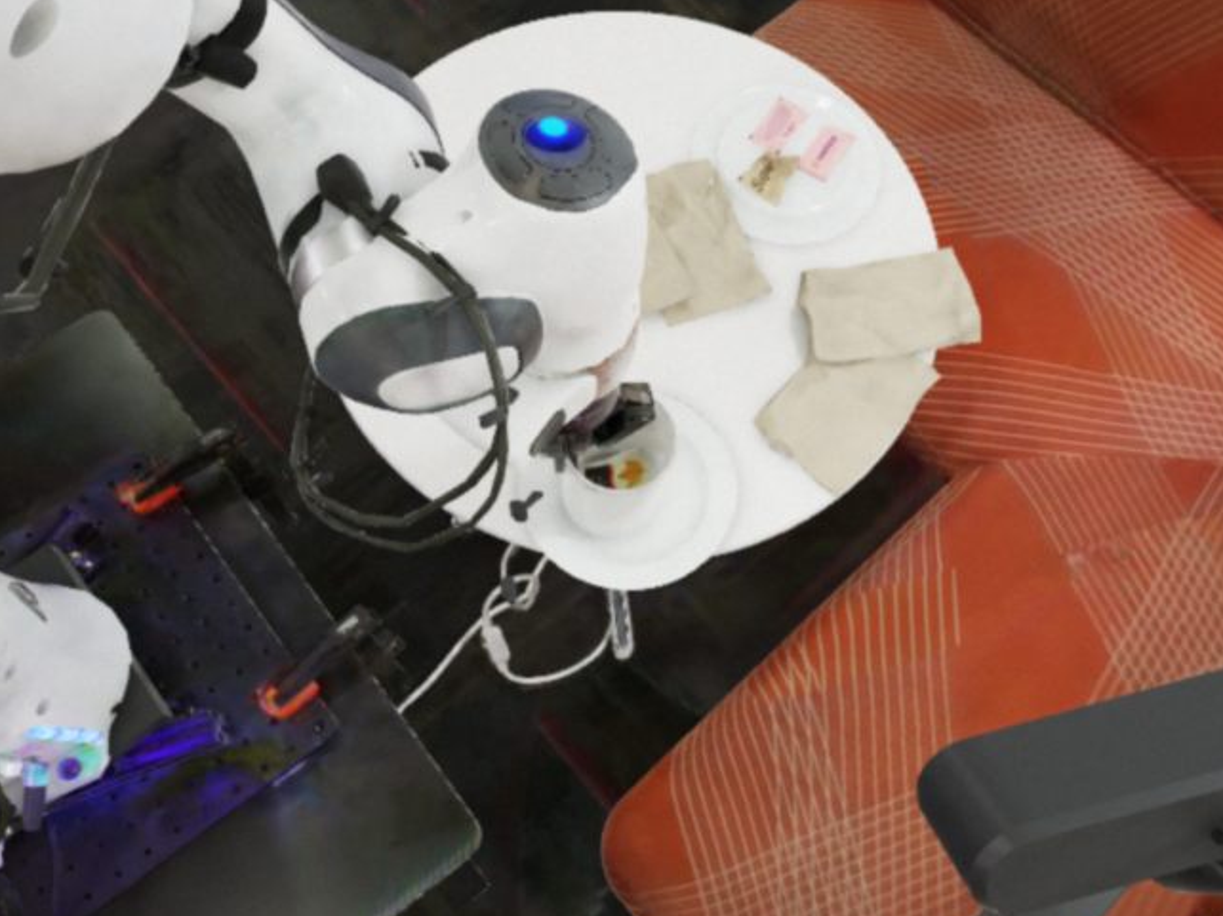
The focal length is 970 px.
Input: How far back from the lens is the pink packet seen at column 781, row 128, in centimetres? Answer in JSON.
Output: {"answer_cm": 96.3}
Input: If you measured the beige napkin seen at column 942, row 305 with a tape, what would you get along its longest side, in centimetres? Answer in JSON.
Output: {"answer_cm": 16.7}
Input: How much distance lies between the brown sugar packet seen at column 768, row 170 and the white plate seen at column 722, row 136, point to point, in centimetres? Answer in JSON.
Output: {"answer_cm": 6.3}
